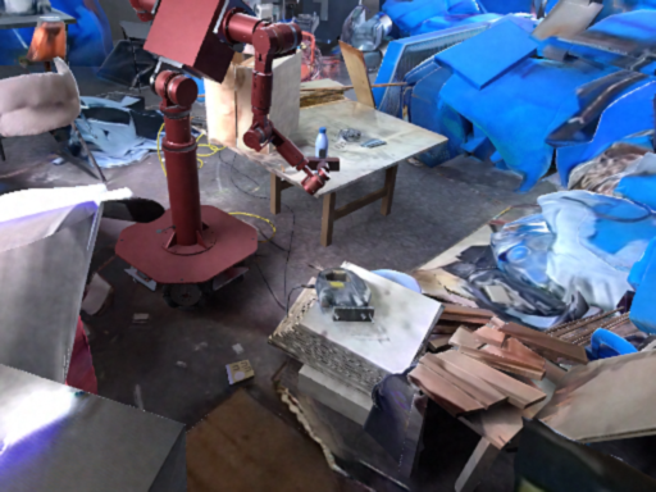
[INFO] camera-to-small yellow box located at 240,368 distance: 2.12 metres.
[INFO] depth of the point at 36,388: 1.07 metres.
[INFO] the point at 354,223 distance from lens: 3.10 metres.
[INFO] the point at 518,87 camera distance: 3.59 metres.
[INFO] the point at 150,192 distance from lens: 3.22 metres.
[INFO] nearest pick (the point at 110,344, the point at 542,231): The point at 110,344.
[INFO] measured depth of the point at 600,454: 1.33 metres.
